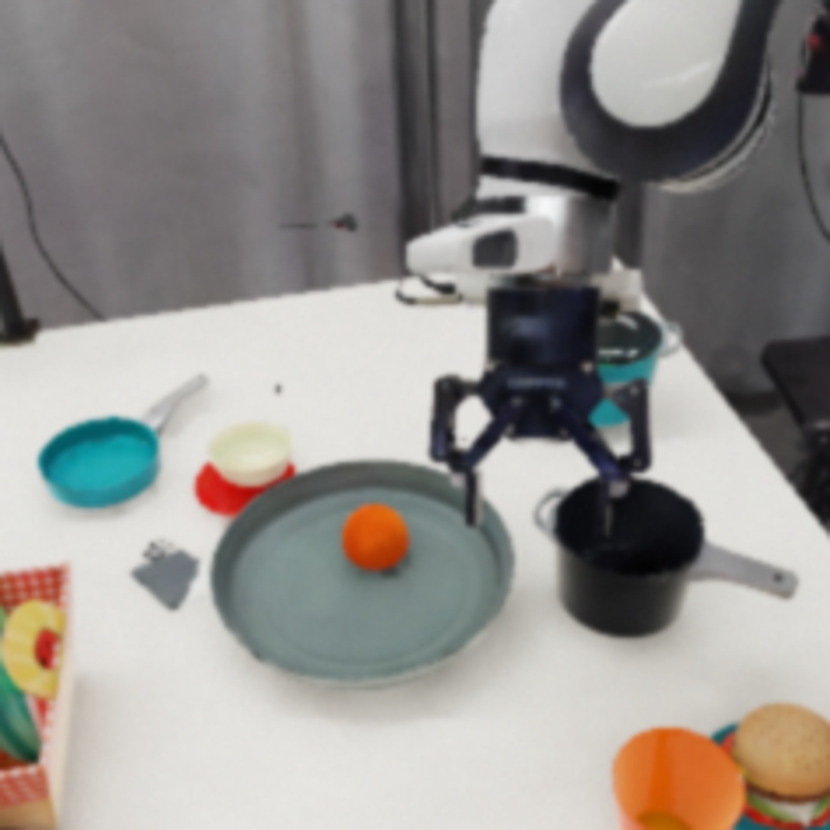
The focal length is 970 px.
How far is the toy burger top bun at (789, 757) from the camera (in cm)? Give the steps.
Actual size ≈ 5.9 cm
Opposite edges: (789, 703), (789, 794)
Size in the image = 794 − 703 = 91 px
Depth = focal length × actual size / size in the image = 970 × 5.9 / 91 = 62.9 cm
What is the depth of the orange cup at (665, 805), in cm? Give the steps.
Actual size ≈ 8.6 cm
Opposite edges: (616, 805), (745, 805)
Size in the image = 745 − 616 = 129 px
Depth = focal length × actual size / size in the image = 970 × 8.6 / 129 = 64.7 cm
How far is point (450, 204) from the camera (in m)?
1.715
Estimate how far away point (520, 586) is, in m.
0.818
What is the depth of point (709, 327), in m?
2.054
